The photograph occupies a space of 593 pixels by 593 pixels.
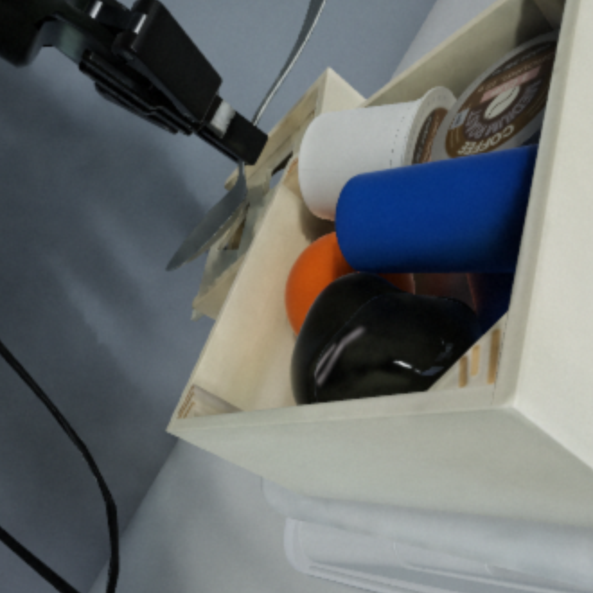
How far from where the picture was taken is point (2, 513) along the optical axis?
2.020 ft

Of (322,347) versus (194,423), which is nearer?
(322,347)

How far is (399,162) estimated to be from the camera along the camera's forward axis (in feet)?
0.530

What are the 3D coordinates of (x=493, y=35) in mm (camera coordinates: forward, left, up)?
(162, -58, 76)

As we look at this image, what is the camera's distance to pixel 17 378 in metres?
0.585

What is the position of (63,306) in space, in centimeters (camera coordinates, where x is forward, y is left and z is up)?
(58.4, 25.2, -1.4)

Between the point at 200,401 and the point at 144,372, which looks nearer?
the point at 200,401

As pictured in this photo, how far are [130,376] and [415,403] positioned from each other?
23.11 inches

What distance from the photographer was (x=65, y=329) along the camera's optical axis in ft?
1.936

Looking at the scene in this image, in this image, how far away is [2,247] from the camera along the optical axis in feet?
1.804

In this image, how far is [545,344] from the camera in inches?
3.22

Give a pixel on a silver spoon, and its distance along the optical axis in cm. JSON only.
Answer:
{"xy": [220, 221], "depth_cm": 36.3}

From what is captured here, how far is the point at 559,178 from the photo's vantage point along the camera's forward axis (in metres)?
0.097

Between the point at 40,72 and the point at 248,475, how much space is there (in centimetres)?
42.5

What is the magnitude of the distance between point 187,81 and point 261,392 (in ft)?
0.577

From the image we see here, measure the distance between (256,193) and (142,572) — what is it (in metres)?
0.450

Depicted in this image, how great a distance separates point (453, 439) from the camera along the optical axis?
9.2 cm

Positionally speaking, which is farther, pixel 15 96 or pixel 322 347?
pixel 15 96
